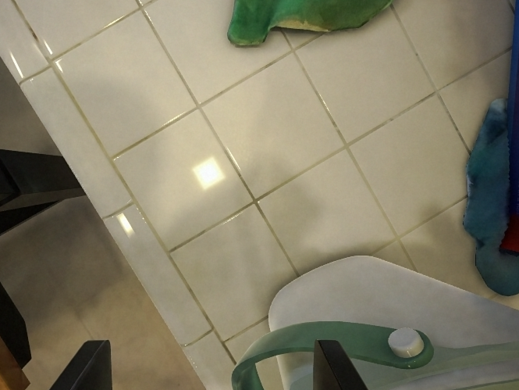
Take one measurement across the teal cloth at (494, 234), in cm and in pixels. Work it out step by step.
True size ≈ 17.8 cm
Edge pixels: (481, 128), (502, 295)
Size in the image = √((502 - 481)² + (295 - 128)²) = 168 px
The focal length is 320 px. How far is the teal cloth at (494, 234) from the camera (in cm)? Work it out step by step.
Distance from the camera = focal length · true size / size in the image = 320 · 17.8 / 168 = 33.9 cm
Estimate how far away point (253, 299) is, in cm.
34.0
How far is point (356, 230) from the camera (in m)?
0.342
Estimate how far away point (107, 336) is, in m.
1.255
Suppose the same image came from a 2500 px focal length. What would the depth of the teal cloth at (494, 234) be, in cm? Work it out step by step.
Distance from the camera = focal length · true size / size in the image = 2500 · 17.8 / 168 = 264.9 cm
